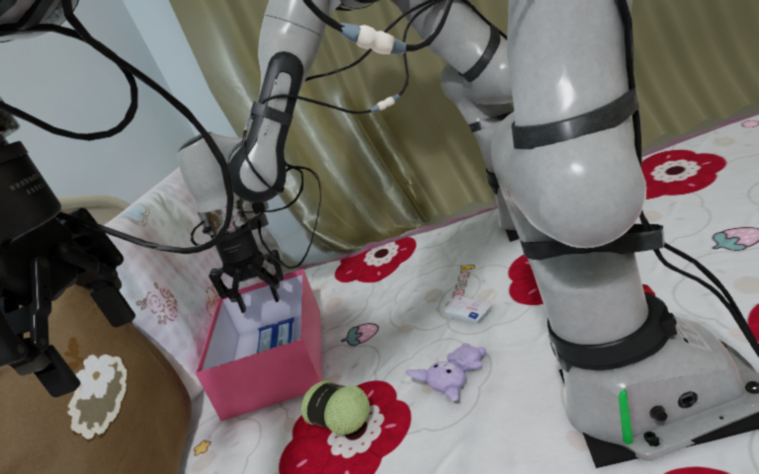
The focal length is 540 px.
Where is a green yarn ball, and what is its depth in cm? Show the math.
Position in the image: (338, 410)
Edge pixels: (302, 401), (368, 414)
Span in pixels = √((368 − 302)² + (414 − 401)²) = 67 px
Actual span ≈ 11.2 cm
Distance from the camera = focal length × actual span / span in pixels = 540 × 11.2 / 67 = 90.3 cm
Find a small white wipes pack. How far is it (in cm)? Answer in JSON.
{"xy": [469, 311], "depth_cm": 98.6}
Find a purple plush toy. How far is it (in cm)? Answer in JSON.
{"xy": [449, 371], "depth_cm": 84.0}
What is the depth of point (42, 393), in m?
0.751
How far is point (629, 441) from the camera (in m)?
0.624
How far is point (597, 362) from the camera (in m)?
0.605
